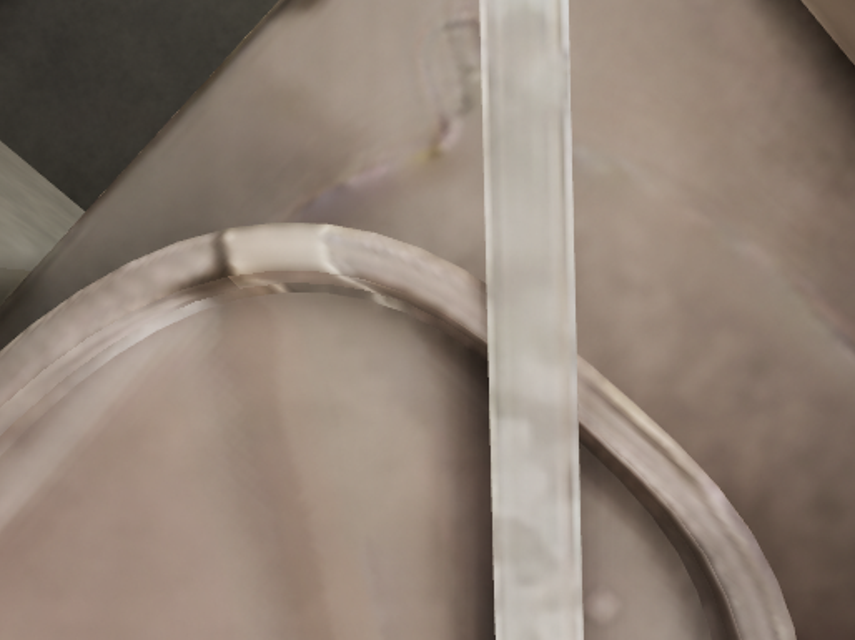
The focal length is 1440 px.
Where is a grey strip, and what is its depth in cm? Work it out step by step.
Position in the image: (538, 188)
Edge pixels: (490, 430), (578, 428)
Size in the image = sqrt((578 - 490)**2 + (430 - 428)**2) = 88 px
Physical size ~ 1.3 cm
Depth = focal length * physical size / size in the image = 1440 * 1.3 / 88 = 21.3 cm
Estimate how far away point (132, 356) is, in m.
0.222
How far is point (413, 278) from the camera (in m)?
0.210
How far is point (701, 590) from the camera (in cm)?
22.0
